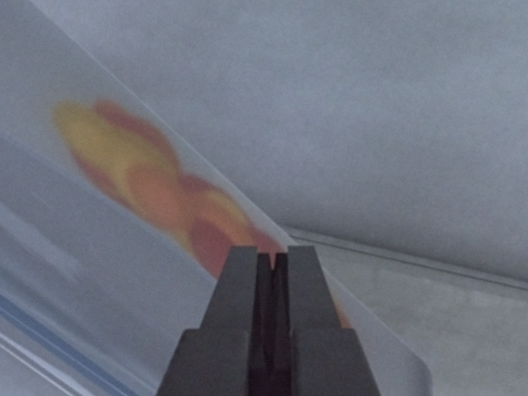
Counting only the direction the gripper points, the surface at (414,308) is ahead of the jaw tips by 266 mm.
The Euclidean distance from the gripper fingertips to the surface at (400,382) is 70 mm.
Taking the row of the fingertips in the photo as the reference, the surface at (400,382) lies below it.
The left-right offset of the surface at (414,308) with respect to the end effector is 77 mm right.
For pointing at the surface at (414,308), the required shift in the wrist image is down.
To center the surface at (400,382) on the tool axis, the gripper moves 30 mm right and 44 mm down.
